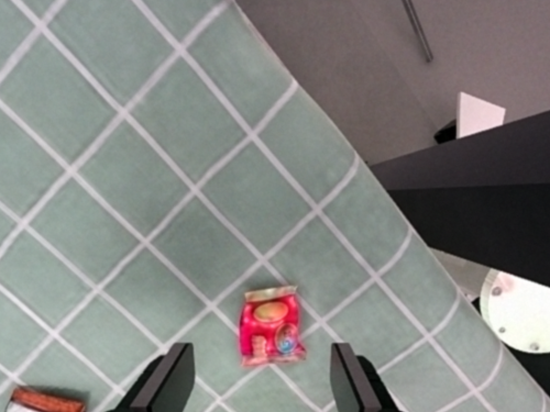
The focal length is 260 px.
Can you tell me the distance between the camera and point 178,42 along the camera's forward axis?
5.20 inches

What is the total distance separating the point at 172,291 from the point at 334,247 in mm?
90

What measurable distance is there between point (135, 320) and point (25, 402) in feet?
0.26

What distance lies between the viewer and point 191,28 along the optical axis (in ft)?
0.43

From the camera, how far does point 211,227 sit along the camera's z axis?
0.13 meters

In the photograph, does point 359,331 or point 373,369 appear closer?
point 373,369

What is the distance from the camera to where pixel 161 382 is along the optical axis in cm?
7.7

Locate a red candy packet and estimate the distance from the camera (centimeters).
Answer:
(279, 315), 12.5 centimeters

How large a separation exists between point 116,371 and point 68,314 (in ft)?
0.14

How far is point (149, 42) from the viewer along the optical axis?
0.433 ft

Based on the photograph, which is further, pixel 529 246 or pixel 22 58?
pixel 529 246

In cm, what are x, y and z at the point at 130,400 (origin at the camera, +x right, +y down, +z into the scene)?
(-4.7, 6.4, 7.4)

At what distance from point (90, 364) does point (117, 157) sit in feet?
0.38

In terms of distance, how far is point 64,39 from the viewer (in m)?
0.13

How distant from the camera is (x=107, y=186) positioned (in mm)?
134

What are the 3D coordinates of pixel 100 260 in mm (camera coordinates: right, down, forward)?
(-92, 32, 135)

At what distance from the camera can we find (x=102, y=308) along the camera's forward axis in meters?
0.14

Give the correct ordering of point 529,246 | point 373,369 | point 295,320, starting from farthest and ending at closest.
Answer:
point 529,246
point 295,320
point 373,369
